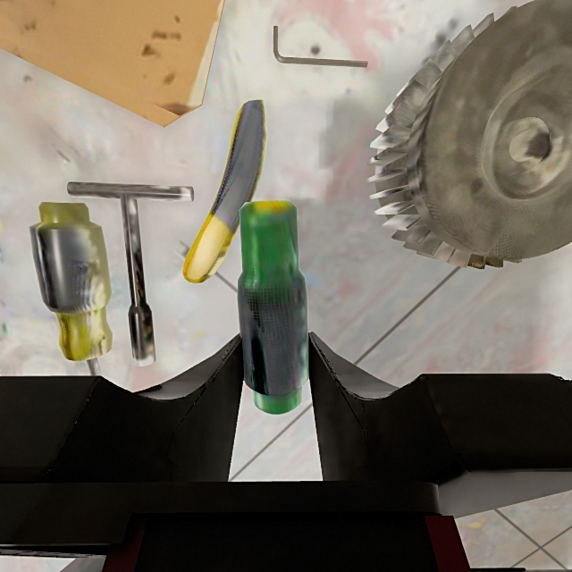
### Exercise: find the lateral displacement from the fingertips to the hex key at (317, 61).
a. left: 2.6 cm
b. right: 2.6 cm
b. right: 2.6 cm

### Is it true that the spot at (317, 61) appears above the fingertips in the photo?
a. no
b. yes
b. yes

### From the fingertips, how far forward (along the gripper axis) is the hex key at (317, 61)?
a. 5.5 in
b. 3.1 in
a. 5.5 in

